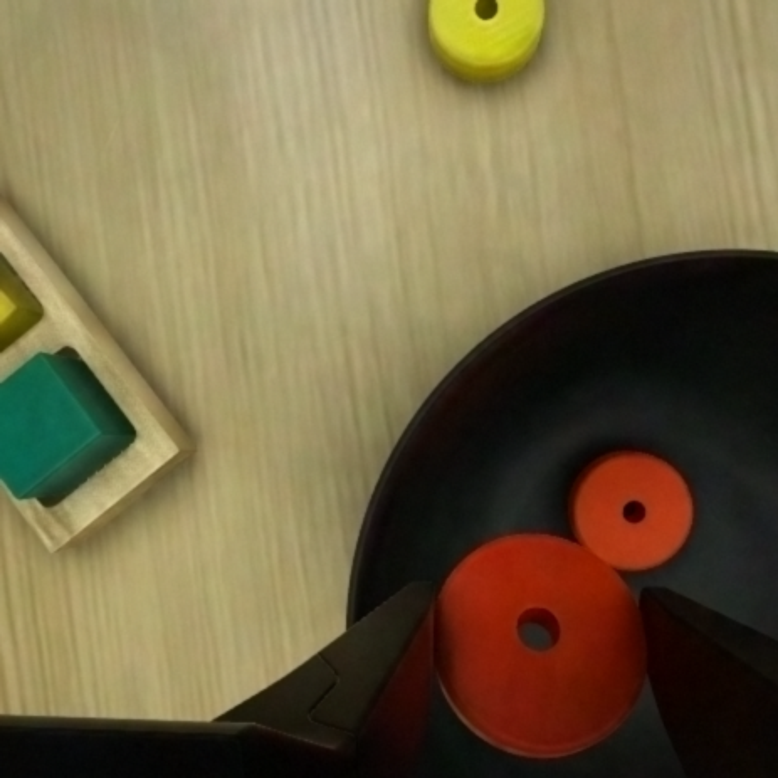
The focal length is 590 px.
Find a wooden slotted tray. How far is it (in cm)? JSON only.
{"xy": [108, 496], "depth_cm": 19.0}
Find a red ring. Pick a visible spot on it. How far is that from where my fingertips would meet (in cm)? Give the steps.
Where the fingertips would meet: at (527, 613), depth ≈ 10.6 cm
Red ring: at (545, 723), depth ≈ 9.3 cm
Forward = object depth - fingertip depth = 9.3 - 10.6 = -1.3 cm
Right of the fingertips ≈ 0.1 cm
Down from the fingertips ≈ 1.3 cm
Straight-line distance = sqrt(forward^2 + right^2 + down^2) = sqrt((-1.3)^2 + 0.1^2 + 1.3^2) = 1.8 cm
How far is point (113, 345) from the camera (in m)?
0.201
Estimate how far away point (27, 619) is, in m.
0.205
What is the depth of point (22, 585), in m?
0.206
